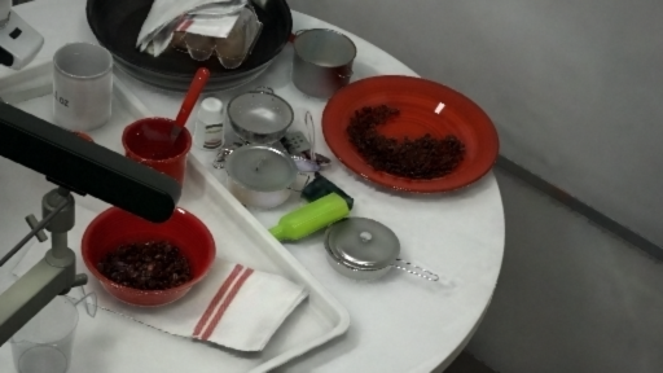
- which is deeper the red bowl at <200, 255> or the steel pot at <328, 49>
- The steel pot.
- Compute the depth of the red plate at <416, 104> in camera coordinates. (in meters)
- Approx. 2.1 m.
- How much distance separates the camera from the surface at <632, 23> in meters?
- Approx. 2.0 m.
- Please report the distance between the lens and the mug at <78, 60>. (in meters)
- Approx. 2.0 m.
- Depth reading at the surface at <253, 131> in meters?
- Approx. 2.0 m.
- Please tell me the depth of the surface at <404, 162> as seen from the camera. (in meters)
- Approx. 2.0 m.
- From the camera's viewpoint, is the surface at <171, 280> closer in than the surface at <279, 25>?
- Yes.
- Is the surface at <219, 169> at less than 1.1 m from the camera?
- No.
